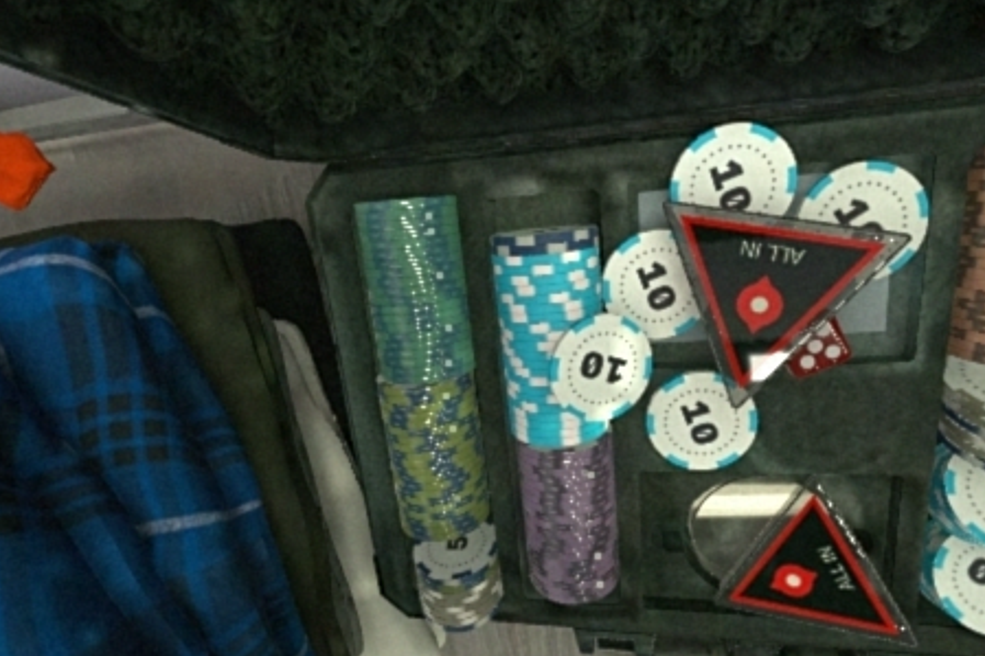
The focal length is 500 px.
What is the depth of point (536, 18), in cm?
12.5
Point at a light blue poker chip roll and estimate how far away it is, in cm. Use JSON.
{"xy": [560, 275], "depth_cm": 16.8}
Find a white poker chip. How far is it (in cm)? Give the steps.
Pixel: (705, 413)
Edges: (647, 420), (756, 420)
Apparent span = 756 − 647 = 109 px
Real span ≈ 3.9 cm
Distance = focal length × real span / apparent span = 500 × 3.9 / 109 = 17.9 cm
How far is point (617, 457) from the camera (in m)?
0.199
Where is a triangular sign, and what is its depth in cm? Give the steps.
Pixel: (788, 262)
Edges: (765, 383), (788, 217)
Apparent span = √((788 − 765)² + (383 − 217)²) = 168 px
Real span ≈ 5.1 cm
Distance = focal length × real span / apparent span = 500 × 5.1 / 168 = 15.2 cm
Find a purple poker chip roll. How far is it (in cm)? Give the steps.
Pixel: (578, 558)
Edges: (524, 520), (616, 510)
Apparent span = √((616 − 524)² + (520 − 510)²) = 93 px
Real span ≈ 3.7 cm
Distance = focal length × real span / apparent span = 500 × 3.7 / 93 = 19.9 cm
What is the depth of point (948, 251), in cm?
16.0
